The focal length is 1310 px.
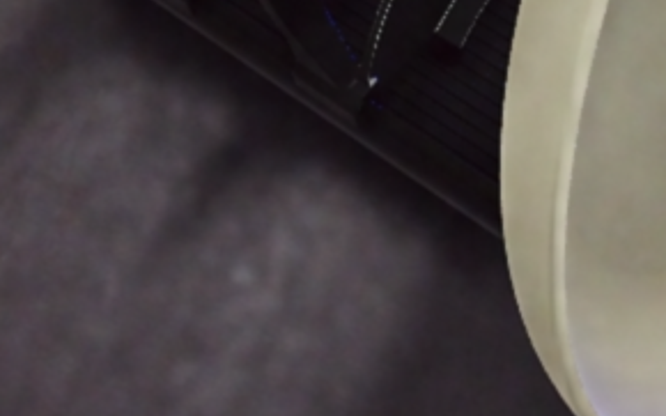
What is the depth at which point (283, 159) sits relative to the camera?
364 millimetres

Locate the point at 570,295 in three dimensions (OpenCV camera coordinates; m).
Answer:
(0.046, 0.017, 0.255)

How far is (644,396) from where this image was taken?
27.6 cm

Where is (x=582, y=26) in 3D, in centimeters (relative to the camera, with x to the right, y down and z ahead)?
(3.4, -2.5, 17.9)

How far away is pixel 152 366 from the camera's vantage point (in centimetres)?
35.2

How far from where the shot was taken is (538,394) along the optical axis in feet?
1.098

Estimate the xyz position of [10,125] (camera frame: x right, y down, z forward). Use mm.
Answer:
(-93, -24, 380)

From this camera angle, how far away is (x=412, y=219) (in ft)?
1.160

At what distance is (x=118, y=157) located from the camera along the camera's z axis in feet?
1.220

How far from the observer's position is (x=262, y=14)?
36.9 centimetres

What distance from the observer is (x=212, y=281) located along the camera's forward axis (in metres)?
0.357

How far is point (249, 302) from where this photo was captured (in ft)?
1.159
